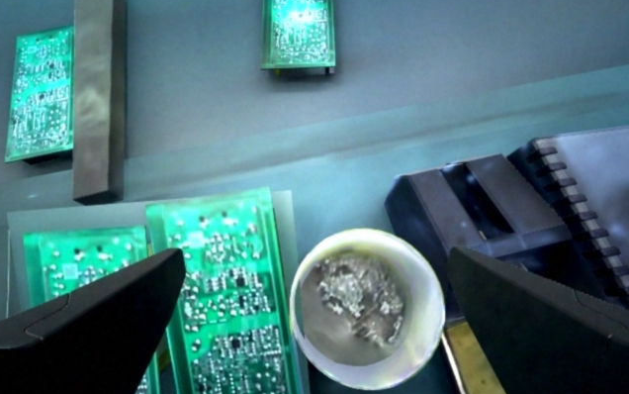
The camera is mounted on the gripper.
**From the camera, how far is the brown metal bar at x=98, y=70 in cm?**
about 36.2 cm

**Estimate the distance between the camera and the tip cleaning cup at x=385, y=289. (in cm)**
about 27.0 cm

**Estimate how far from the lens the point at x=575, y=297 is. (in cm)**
about 7.0 cm

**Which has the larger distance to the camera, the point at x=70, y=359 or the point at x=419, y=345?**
the point at x=419, y=345

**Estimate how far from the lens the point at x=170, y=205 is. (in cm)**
about 21.6 cm

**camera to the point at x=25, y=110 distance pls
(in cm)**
about 35.6 cm

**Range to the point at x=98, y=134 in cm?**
about 33.3 cm

